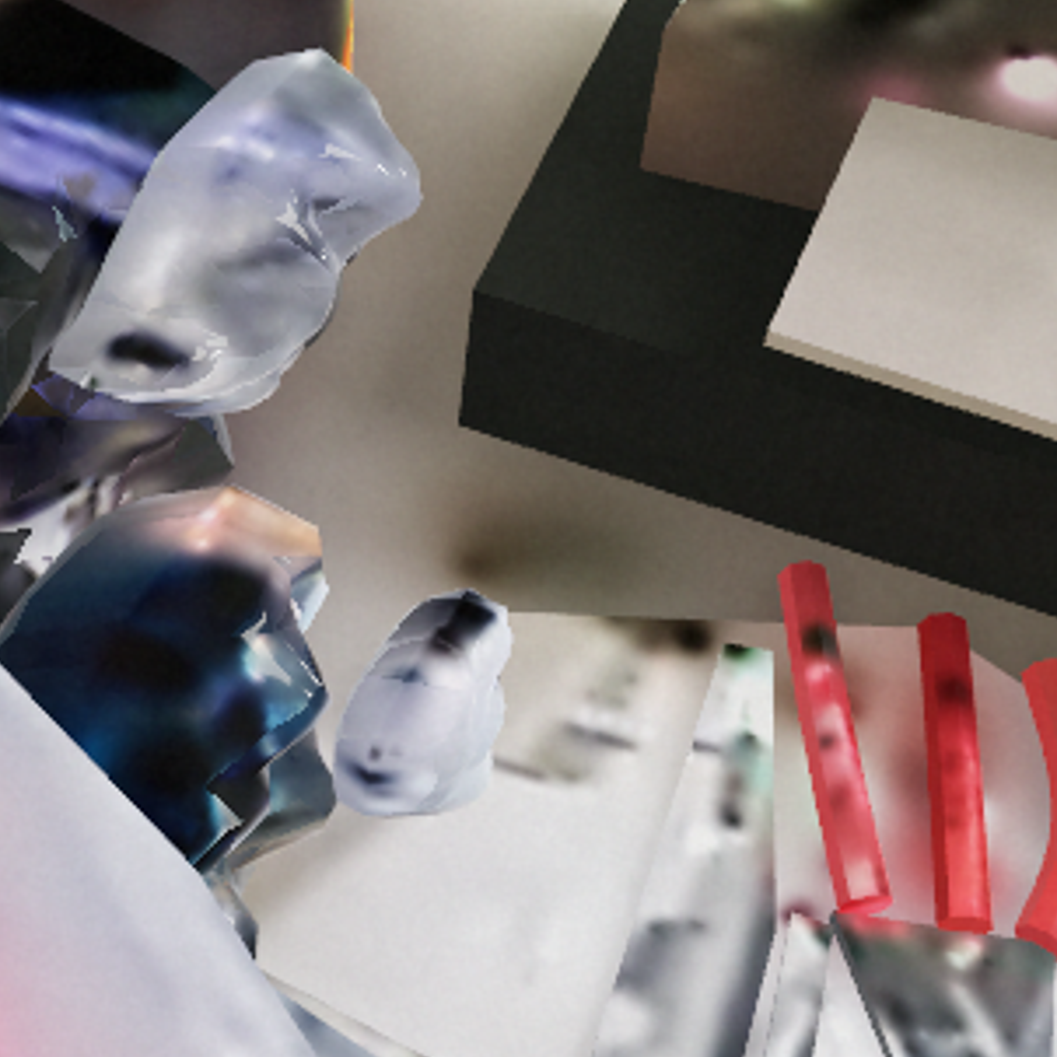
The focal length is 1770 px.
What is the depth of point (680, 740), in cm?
45.1
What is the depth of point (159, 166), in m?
0.364
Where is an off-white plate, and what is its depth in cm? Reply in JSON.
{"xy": [971, 295], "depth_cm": 43.1}
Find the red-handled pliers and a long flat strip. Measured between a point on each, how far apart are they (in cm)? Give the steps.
Red-handled pliers: pixel (936, 988), depth ≈ 41.0 cm
Long flat strip: pixel (705, 946), depth ≈ 40.7 cm
Difference across the image ≈ 5.5 cm
Depth difference = 41.0 − 40.7 = 0.3 cm
Total distance = √(difference across the image² + depth difference²) = √(5.5² + 0.3²) = 5.5 cm
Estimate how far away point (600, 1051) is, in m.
0.387
